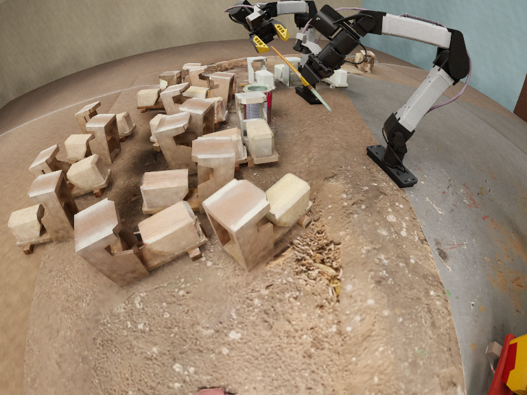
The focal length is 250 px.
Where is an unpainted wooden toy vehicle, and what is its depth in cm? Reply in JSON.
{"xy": [237, 230], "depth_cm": 39.6}
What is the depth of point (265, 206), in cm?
42.2
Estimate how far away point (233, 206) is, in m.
0.428
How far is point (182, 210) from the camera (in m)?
0.489
